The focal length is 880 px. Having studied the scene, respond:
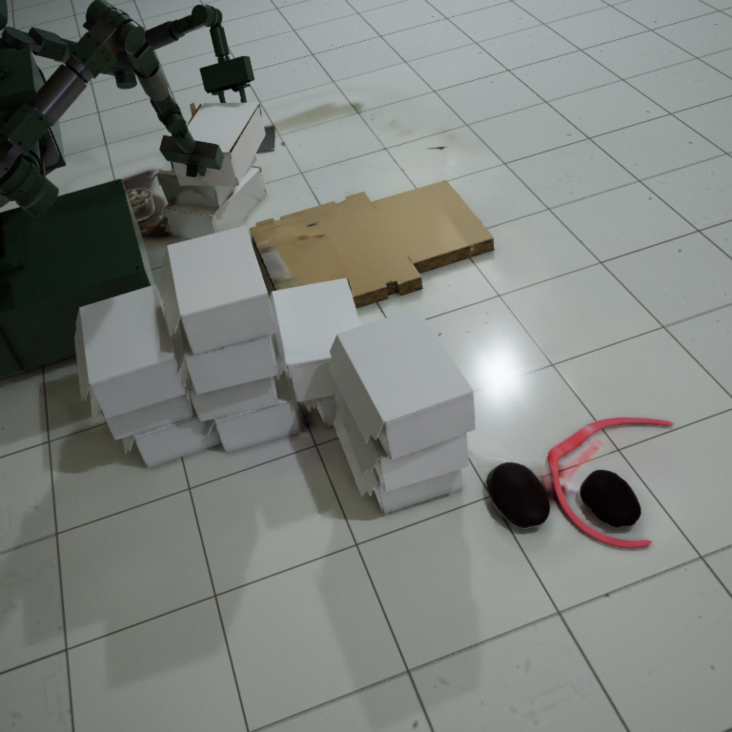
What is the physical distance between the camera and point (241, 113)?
2596 mm

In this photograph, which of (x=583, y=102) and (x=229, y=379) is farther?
(x=583, y=102)

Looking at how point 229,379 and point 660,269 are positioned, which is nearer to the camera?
point 229,379

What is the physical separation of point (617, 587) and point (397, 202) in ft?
4.668

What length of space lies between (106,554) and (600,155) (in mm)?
1937

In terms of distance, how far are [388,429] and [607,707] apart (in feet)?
2.025

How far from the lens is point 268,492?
1.970m

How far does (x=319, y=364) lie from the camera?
194.5cm

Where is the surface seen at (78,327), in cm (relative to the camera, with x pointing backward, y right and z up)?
(-201.8, -66.2, 8.9)

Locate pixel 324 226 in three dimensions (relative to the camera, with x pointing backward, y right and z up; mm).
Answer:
(-2647, -125, 422)

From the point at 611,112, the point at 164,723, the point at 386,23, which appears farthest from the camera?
the point at 386,23

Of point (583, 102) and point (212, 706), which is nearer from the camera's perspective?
point (212, 706)

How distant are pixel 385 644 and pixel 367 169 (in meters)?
1.756

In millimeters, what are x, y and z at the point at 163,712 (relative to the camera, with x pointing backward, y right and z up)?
(-1616, -374, -639)

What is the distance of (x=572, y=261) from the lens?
243.6 centimetres

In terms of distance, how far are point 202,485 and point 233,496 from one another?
0.085m

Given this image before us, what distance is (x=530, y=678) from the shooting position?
61.88 inches

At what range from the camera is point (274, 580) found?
1.795m

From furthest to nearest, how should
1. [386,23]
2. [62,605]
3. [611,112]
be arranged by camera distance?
[386,23] > [611,112] > [62,605]

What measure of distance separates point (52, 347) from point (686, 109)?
2.177 meters

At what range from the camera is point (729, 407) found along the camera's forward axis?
1.974 m

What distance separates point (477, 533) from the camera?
71.45 inches

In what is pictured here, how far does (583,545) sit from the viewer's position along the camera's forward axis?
175.9cm
